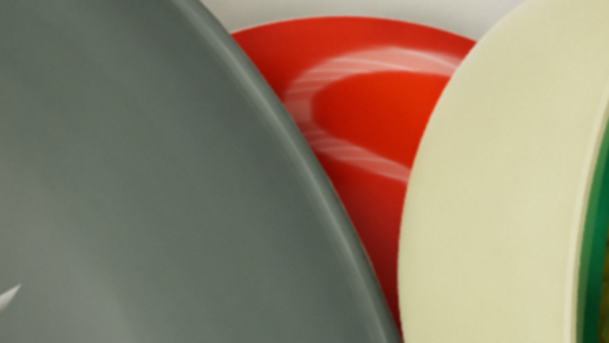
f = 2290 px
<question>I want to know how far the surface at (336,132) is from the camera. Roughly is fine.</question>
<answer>Roughly 12 inches.</answer>
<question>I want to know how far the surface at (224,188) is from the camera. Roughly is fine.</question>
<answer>Roughly 11 inches.</answer>
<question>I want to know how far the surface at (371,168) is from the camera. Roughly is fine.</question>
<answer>Roughly 12 inches.</answer>
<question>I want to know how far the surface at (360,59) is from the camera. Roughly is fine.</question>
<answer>Roughly 12 inches.</answer>
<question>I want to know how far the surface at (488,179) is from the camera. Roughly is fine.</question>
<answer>Roughly 9 inches.</answer>
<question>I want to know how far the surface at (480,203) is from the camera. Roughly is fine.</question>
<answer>Roughly 9 inches.</answer>
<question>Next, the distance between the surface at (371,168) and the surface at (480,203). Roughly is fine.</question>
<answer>Roughly 3 inches.</answer>
